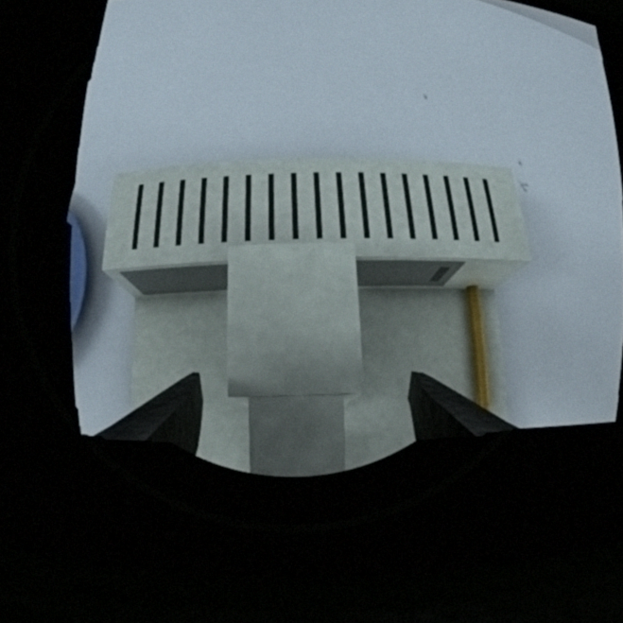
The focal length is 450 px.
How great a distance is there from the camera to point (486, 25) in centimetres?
41.2

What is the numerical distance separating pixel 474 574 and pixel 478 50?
50.8 centimetres

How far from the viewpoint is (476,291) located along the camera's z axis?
267mm

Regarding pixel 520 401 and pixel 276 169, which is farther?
pixel 520 401

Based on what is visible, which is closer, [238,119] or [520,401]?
[520,401]

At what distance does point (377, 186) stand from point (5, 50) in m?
0.233

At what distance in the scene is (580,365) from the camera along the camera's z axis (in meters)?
0.313

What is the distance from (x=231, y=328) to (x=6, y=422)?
0.392ft

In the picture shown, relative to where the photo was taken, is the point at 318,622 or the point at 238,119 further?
the point at 238,119

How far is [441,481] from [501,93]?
46.7cm

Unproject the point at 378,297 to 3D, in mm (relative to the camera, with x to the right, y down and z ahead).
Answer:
(41, -9, 272)

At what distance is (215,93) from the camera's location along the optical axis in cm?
36.9

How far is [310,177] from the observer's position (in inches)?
9.23

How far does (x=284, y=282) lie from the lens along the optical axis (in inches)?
5.43

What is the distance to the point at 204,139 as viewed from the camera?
35.5cm

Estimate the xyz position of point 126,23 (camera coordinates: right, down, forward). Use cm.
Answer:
(-19.8, -32.7, 40.1)

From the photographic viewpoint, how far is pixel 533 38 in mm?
413
